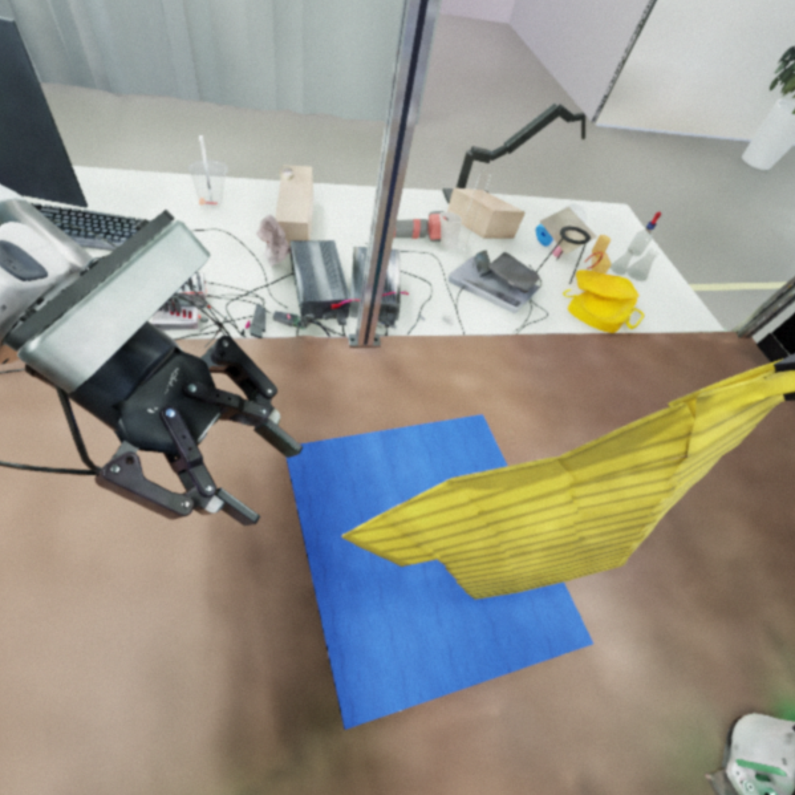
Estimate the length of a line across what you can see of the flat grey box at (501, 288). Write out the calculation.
Real span ≈ 23.0 cm
Edge pixels: (457, 268), (529, 301)
Span in pixels = √((529 - 457)² + (301 - 268)²) = 79 px
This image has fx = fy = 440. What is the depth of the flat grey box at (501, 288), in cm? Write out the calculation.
Distance from the camera = focal length · real span / span in pixels = 440 · 23.0 / 79 = 128.1 cm
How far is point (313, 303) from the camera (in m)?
1.085
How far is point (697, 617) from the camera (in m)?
0.858
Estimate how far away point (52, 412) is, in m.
0.880
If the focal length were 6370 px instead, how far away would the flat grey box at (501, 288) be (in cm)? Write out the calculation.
Distance from the camera = focal length · real span / span in pixels = 6370 · 23.0 / 79 = 1854.6 cm
